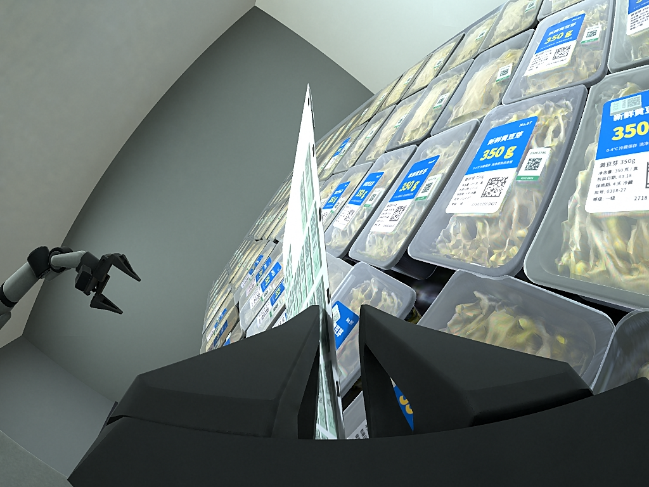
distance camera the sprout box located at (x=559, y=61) That's 209 millimeters.
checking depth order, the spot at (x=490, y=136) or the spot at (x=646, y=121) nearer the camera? Looks like the spot at (x=646, y=121).
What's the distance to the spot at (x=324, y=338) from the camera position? It's roughly 101 millimeters from the lens.
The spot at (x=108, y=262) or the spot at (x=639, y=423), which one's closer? Going with the spot at (x=639, y=423).
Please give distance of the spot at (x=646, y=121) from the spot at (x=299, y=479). Roughly 226 millimeters in a straight line.
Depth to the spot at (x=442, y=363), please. It's 41 millimeters away.
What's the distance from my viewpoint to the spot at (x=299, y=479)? Depth: 22 millimeters.
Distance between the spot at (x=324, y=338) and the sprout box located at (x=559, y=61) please Around 309 millimeters.
